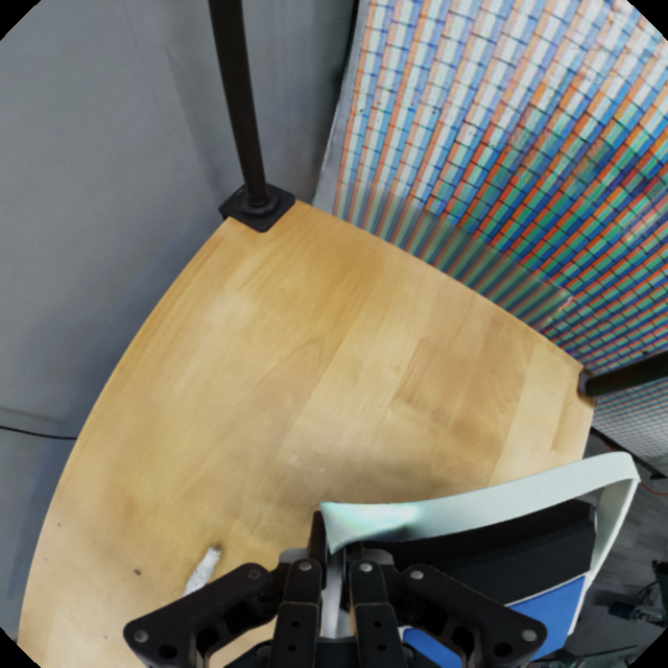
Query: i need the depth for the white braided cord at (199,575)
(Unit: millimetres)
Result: 224 millimetres
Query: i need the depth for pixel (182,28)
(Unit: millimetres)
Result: 199 millimetres
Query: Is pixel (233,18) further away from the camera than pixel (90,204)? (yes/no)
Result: no
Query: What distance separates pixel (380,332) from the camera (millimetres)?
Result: 343 millimetres
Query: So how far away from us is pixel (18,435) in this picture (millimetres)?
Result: 282 millimetres
